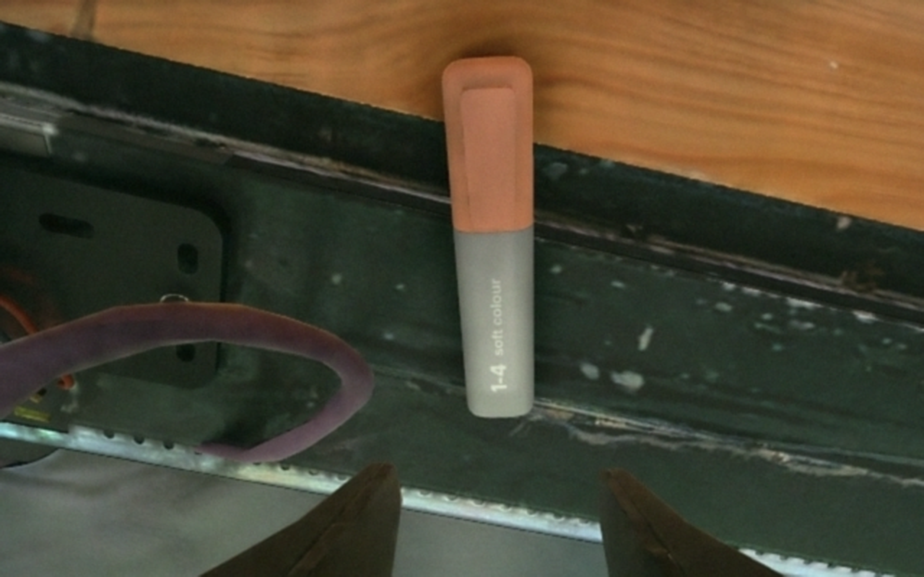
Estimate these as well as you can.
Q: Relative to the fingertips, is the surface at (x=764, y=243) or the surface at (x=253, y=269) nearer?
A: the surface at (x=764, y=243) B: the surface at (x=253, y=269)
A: B
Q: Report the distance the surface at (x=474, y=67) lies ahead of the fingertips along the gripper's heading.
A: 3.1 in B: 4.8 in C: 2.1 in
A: A
